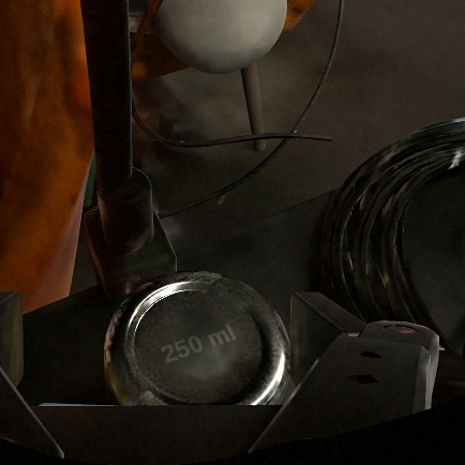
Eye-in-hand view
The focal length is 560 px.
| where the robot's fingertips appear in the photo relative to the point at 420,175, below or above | Below. |
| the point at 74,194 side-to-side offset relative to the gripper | 0.054 metres left. |
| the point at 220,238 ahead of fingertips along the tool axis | 0.132 metres. |
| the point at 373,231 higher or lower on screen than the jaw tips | Higher. |
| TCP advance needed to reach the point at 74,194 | 0.219 metres. |
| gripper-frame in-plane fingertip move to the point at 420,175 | 0.132 metres right; 0.039 metres up. |
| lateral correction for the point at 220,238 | 0.030 metres right. |
